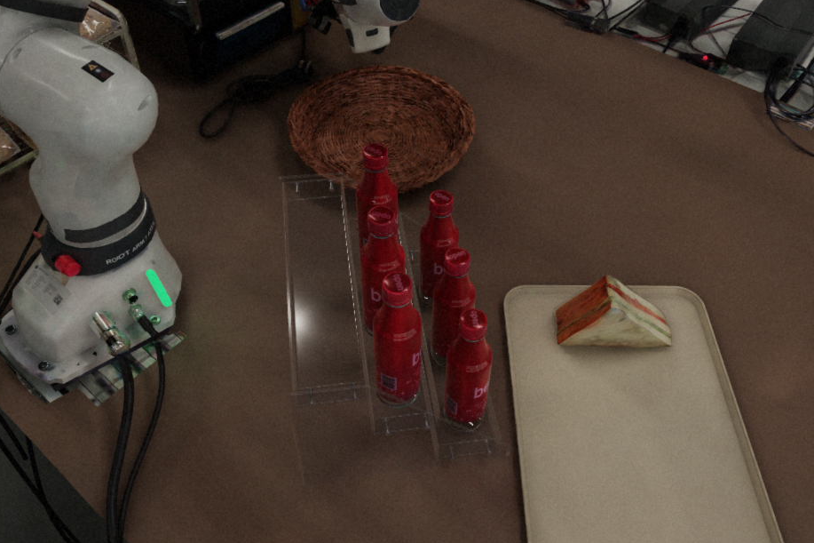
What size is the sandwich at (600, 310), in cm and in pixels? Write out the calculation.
Actual size ≈ 13.8 cm
Edge pixels: (552, 310), (660, 310)
Size in pixels = 660 - 552 = 108 px
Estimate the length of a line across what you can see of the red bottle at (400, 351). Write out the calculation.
Actual size ≈ 4.8 cm
Edge pixels: (373, 351), (421, 351)
Size in pixels = 421 - 373 = 48 px
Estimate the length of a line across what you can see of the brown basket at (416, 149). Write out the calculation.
Actual size ≈ 29.3 cm
Edge pixels: (293, 100), (467, 148)
Size in pixels = √((467 - 293)² + (148 - 100)²) = 180 px
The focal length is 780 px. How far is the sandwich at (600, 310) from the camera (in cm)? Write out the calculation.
Distance from the camera = focal length · actual size / size in pixels = 780 · 13.8 / 108 = 99.7 cm
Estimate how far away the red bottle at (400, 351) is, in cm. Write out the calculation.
Distance from the camera = focal length · actual size / size in pixels = 780 · 4.8 / 48 = 78.0 cm
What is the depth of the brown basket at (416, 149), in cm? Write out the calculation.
Distance from the camera = focal length · actual size / size in pixels = 780 · 29.3 / 180 = 127.0 cm
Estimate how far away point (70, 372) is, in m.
0.923
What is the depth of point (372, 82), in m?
1.320
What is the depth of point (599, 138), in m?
1.292
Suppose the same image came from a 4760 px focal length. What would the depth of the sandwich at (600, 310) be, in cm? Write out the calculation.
Distance from the camera = focal length · actual size / size in pixels = 4760 · 13.8 / 108 = 608.2 cm
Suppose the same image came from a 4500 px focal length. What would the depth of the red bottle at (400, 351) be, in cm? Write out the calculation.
Distance from the camera = focal length · actual size / size in pixels = 4500 · 4.8 / 48 = 450.0 cm
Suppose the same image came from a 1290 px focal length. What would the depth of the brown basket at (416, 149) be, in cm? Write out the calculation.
Distance from the camera = focal length · actual size / size in pixels = 1290 · 29.3 / 180 = 210.0 cm
